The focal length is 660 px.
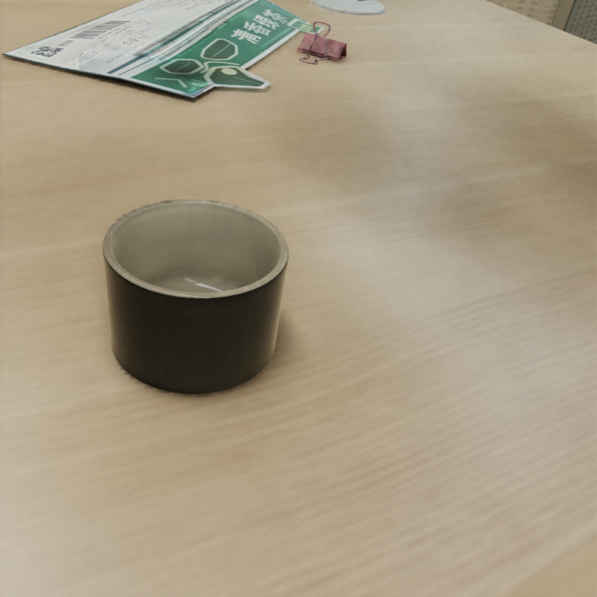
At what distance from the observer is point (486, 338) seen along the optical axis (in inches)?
9.72

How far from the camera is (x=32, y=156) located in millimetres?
320

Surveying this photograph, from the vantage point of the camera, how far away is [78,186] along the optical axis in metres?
0.30

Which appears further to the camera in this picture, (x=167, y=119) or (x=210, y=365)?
(x=167, y=119)

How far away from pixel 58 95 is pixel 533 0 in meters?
1.08

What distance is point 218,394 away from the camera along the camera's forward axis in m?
0.21

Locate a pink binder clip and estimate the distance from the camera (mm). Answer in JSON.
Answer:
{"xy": [311, 41], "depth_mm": 510}

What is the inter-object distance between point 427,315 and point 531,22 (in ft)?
1.86

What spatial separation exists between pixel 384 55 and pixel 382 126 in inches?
6.08

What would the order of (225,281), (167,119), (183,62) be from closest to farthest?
(225,281), (167,119), (183,62)

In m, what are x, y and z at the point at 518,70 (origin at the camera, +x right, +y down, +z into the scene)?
(0.180, -0.186, 0.542)

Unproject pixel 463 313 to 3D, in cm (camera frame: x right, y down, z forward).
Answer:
(6.4, 0.6, 25.8)

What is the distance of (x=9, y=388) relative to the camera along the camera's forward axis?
19.9 cm

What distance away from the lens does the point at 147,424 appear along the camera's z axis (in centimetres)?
19.4

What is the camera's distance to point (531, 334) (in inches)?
9.92

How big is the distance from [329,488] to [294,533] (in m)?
0.02

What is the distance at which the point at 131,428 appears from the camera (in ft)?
0.63

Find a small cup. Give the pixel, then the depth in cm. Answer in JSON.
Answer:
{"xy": [161, 295], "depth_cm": 18.2}

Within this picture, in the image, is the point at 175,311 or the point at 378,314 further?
the point at 378,314
